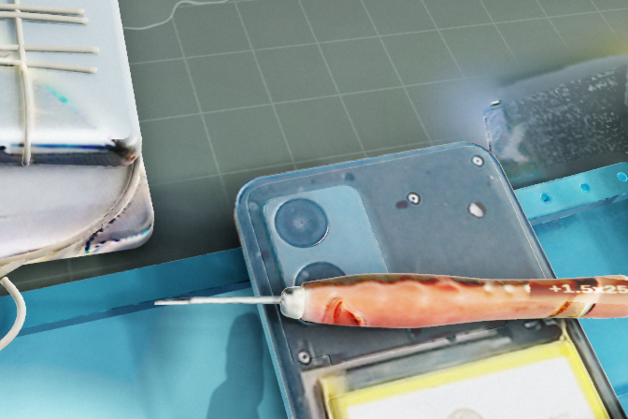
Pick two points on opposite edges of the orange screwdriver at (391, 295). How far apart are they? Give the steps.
True span ≈ 1.3 cm
Opposite edges: (391, 273), (391, 328)
Span in pixels = 328 - 273 = 55 px
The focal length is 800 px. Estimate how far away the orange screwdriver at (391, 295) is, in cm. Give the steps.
Distance from the camera = focal length · true span / span in pixels = 800 · 1.3 / 55 = 18.9 cm
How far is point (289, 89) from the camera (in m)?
0.27
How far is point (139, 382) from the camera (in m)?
0.20
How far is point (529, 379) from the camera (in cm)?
18.6
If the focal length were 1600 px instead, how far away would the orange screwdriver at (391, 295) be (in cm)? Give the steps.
Distance from the camera = focal length · true span / span in pixels = 1600 · 1.3 / 55 = 37.8 cm
